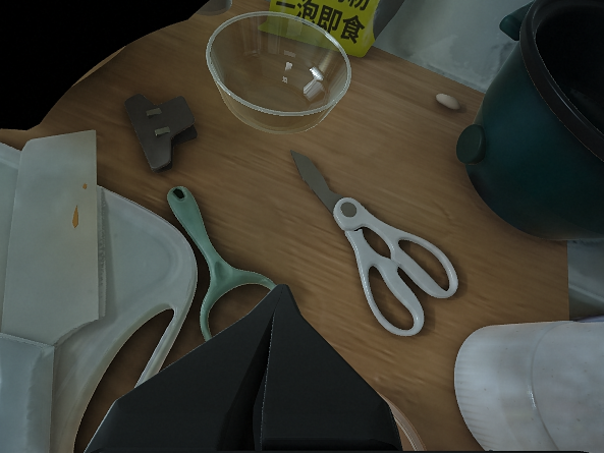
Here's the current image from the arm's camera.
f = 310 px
Compare the depth of the clear bowl near 297,76 and the white cutting board near 135,293; which is closer to the camera?
Options: the clear bowl | the white cutting board

the white cutting board

what is distance of the green peeler near 188,206 to the camera
Options: 12 centimetres | 25 centimetres

25 centimetres

What's the distance from my viewpoint to pixel 20,244?
Options: 20 centimetres | 32 centimetres

20 centimetres

